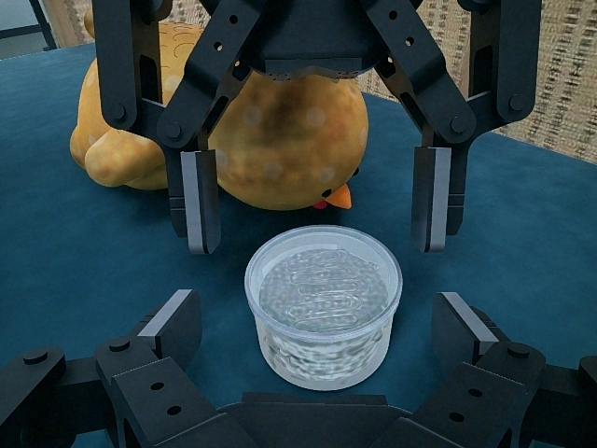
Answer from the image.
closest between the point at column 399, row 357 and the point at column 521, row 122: The point at column 399, row 357
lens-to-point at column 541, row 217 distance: 23.1 cm
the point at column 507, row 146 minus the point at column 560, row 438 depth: 20.9 cm
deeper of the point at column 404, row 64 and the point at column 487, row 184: The point at column 487, row 184
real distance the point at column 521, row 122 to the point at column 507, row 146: 31.1 cm
